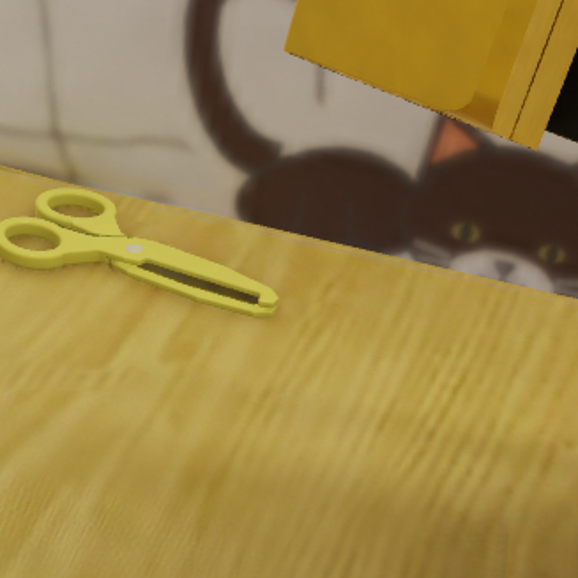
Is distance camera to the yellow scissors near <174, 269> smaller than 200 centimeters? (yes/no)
yes

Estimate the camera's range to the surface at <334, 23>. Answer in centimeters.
It's roughly 14.1 centimeters from the lens.

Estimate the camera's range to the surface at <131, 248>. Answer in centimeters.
63.5 centimeters or so.

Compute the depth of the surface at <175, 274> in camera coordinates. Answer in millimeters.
About 627 millimeters from the camera.

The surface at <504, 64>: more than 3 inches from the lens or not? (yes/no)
yes

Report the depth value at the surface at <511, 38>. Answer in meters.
Around 0.118 meters.

